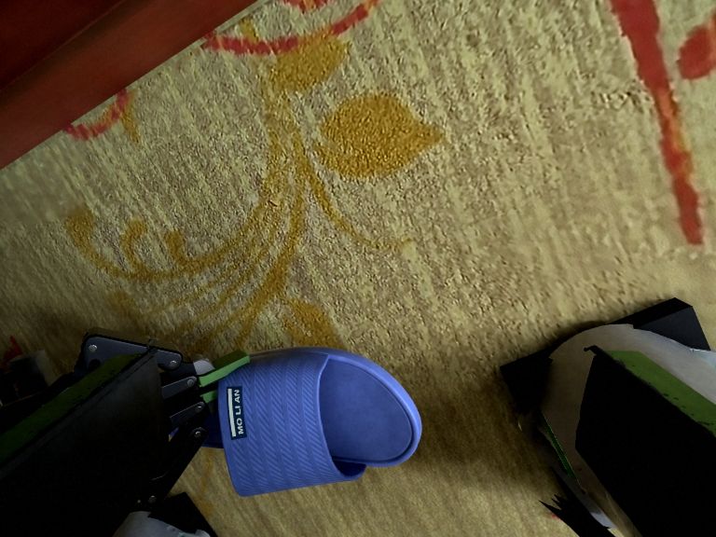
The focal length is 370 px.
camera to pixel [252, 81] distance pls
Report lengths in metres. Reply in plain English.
In camera coordinates, pixel [252, 81] has a depth of 0.349 metres.

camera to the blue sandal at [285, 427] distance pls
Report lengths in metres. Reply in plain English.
In camera coordinates, the blue sandal at [285, 427] has a depth of 0.256 metres.

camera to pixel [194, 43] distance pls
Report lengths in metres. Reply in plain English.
In camera coordinates, pixel [194, 43] has a depth of 0.348 metres.

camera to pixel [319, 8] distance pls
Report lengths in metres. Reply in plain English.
In camera coordinates, pixel [319, 8] has a depth of 0.326 metres.

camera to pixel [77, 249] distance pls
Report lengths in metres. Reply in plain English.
In camera coordinates, pixel [77, 249] has a depth of 0.424 metres.

